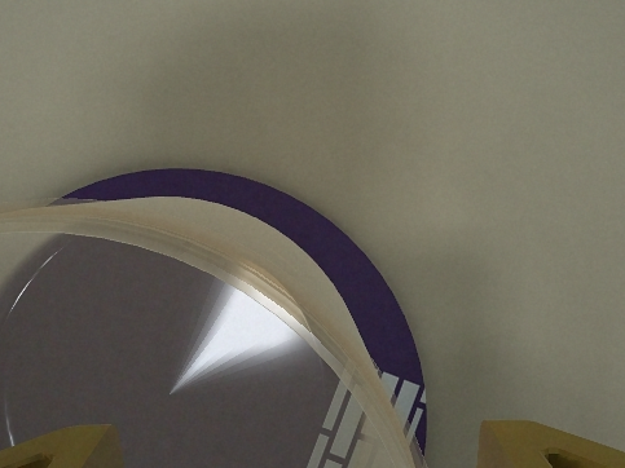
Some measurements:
Quick one: lateral offset from the jaws to point (89, 71)?
A. 5 centimetres right B. 5 centimetres left
B.
What's the along-axis gap between the gripper tips and point (89, 71)?
A. 7 centimetres B. 12 centimetres C. 2 centimetres D. 4 centimetres
B.
